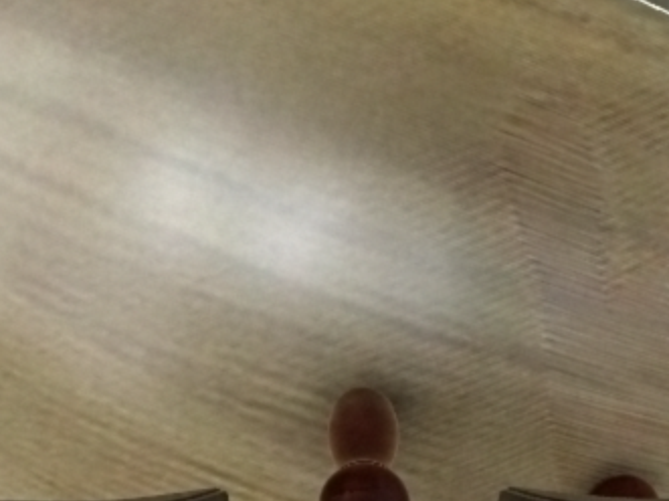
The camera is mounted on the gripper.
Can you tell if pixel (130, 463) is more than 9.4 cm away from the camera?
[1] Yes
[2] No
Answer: 1
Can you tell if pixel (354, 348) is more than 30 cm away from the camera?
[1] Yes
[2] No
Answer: 2
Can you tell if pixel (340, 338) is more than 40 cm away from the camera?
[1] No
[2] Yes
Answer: 1
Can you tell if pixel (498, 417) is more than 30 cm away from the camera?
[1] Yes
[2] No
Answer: 2
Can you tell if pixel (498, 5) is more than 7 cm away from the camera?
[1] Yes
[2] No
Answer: 1
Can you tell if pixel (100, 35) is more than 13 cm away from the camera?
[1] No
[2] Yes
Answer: 2
